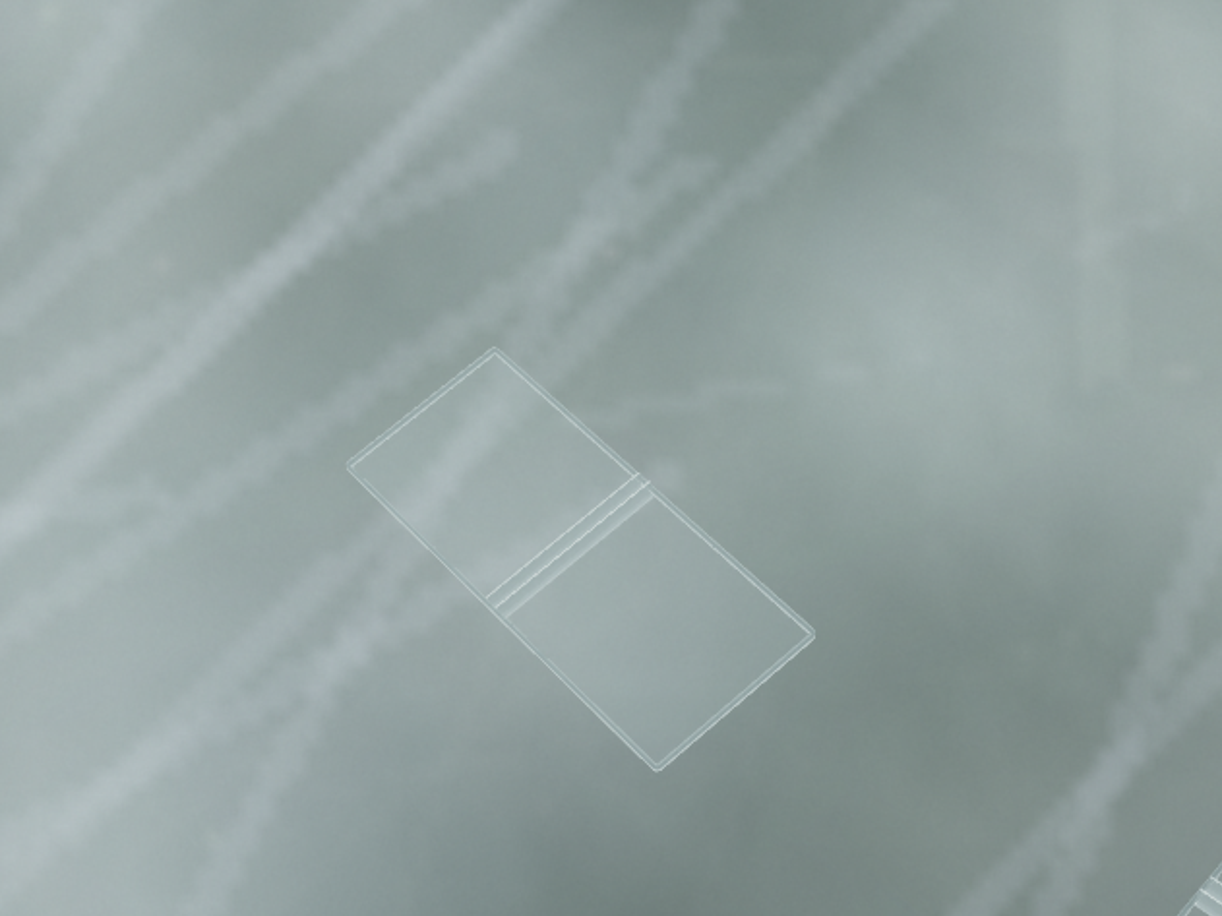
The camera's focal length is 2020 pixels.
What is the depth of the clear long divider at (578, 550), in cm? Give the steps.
True size ≈ 4.6 cm
Edges: (507, 625), (646, 482)
Size in pixels = √((646 - 507)² + (625 - 482)²) = 199 px
Distance = focal length × true size / size in pixels = 2020 × 4.6 / 199 = 46.7 cm
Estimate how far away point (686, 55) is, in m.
0.53
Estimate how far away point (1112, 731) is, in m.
0.42
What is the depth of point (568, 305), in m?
0.50
